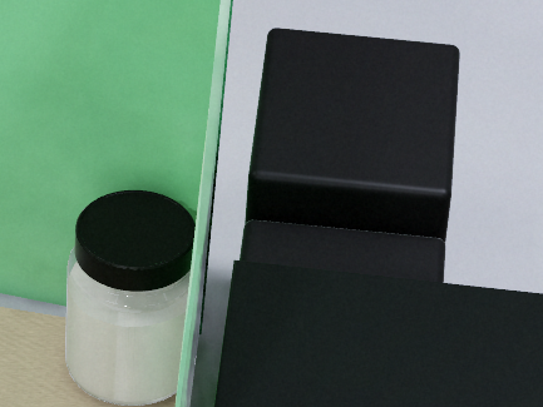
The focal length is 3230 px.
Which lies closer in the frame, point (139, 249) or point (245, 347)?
point (245, 347)

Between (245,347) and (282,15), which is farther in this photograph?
(282,15)

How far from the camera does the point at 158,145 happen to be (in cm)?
281.9

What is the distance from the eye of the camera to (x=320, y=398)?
2.29 meters

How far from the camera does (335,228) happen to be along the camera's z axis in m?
2.62

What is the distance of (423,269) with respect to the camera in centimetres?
258.7

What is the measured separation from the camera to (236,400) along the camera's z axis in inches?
89.83

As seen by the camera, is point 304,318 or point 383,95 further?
point 383,95

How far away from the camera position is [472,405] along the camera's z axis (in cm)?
229.2

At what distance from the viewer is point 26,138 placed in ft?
9.35

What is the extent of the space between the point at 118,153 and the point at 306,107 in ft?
0.77

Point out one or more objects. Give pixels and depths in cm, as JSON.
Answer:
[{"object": "black box", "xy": [355, 153], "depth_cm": 262.8}]

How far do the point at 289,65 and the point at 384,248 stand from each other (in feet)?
0.66

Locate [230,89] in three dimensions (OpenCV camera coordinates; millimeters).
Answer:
(-41, -114, 3223)

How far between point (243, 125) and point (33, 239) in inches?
13.33

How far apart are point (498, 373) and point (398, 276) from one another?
276 millimetres

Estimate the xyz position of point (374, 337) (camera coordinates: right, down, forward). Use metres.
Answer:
(0.075, 0.097, 2.340)

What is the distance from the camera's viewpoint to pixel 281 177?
260.2 centimetres
